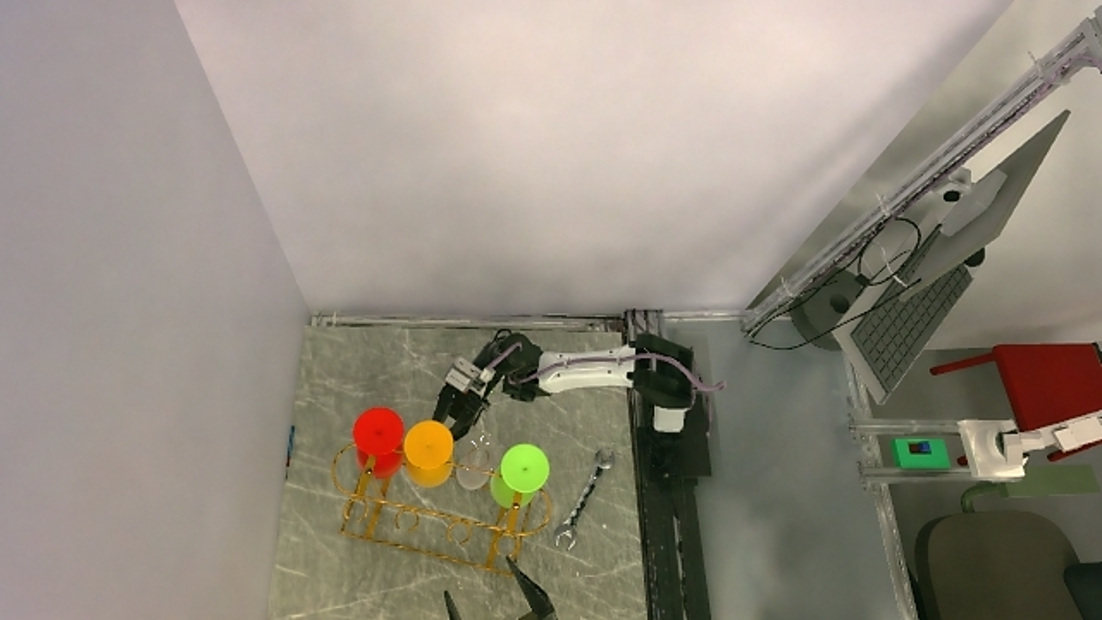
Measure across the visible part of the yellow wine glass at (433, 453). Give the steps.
Actual span ≈ 7.2 cm
Endpoints: (405, 453), (452, 453)
Apparent span = 452 - 405 = 47 px
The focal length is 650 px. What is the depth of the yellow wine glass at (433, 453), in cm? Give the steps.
Depth = focal length * actual span / apparent span = 650 * 7.2 / 47 = 99.6 cm
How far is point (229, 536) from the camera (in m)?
0.954
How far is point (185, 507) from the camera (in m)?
0.780
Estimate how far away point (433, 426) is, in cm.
102.4
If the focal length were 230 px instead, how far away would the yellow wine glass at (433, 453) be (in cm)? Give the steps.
Depth = focal length * actual span / apparent span = 230 * 7.2 / 47 = 35.2 cm
